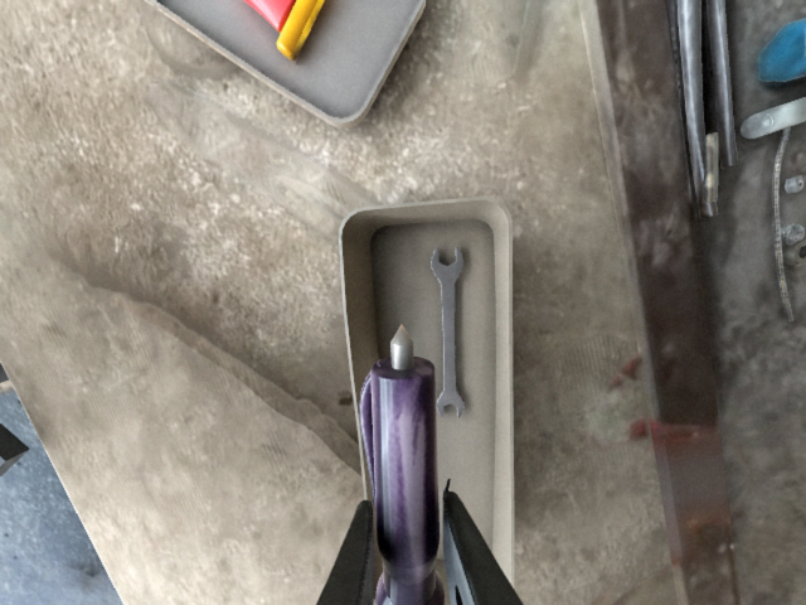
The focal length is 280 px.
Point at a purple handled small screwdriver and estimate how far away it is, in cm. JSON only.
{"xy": [411, 519], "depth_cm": 7.1}
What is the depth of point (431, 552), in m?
0.075
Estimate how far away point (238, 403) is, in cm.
18.4
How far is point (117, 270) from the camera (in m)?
0.174
